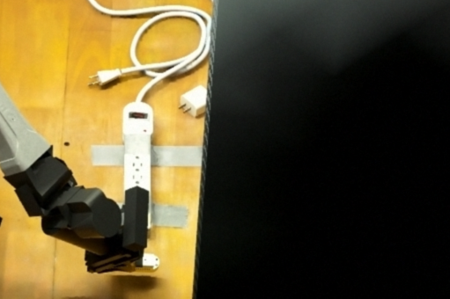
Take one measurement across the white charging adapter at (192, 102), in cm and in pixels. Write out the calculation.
True size ~ 4.8 cm
Opposite edges: (191, 115), (194, 87)
Size in the image = sqrt((194 - 191)**2 + (115 - 87)**2) = 28 px
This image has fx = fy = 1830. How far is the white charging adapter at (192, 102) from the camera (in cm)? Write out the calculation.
Depth = focal length * true size / size in the image = 1830 * 4.8 / 28 = 313.7 cm
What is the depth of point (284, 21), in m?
1.715
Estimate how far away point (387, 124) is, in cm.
181.4
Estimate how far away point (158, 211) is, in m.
2.955
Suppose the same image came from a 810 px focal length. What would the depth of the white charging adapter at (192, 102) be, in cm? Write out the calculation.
Depth = focal length * true size / size in the image = 810 * 4.8 / 28 = 138.9 cm
